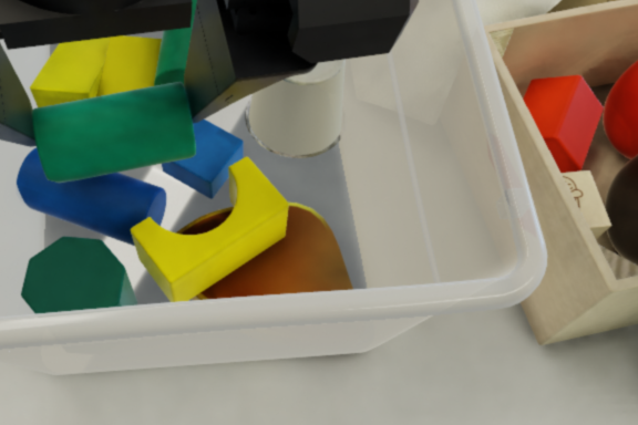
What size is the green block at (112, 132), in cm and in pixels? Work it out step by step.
Actual size ~ 6.0 cm
Edges: (36, 147), (191, 118)
Size in the image = sqrt((191 - 36)**2 + (147 - 118)**2) = 158 px
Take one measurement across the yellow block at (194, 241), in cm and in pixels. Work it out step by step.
Actual size ~ 6.3 cm
Edges: (148, 271), (275, 189)
Size in the image = sqrt((275 - 148)**2 + (271 - 189)**2) = 151 px
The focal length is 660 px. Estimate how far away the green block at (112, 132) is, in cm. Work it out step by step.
Distance = focal length * actual size / size in the image = 660 * 6.0 / 158 = 25.1 cm
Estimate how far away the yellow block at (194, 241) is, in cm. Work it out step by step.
Distance = focal length * actual size / size in the image = 660 * 6.3 / 151 = 27.5 cm
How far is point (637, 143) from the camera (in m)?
0.312
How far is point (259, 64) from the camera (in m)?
0.206
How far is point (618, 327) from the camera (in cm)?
29.4
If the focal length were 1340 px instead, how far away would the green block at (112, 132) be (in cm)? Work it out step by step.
Distance = focal length * actual size / size in the image = 1340 * 6.0 / 158 = 50.9 cm
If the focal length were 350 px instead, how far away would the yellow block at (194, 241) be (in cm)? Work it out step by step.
Distance = focal length * actual size / size in the image = 350 * 6.3 / 151 = 14.6 cm
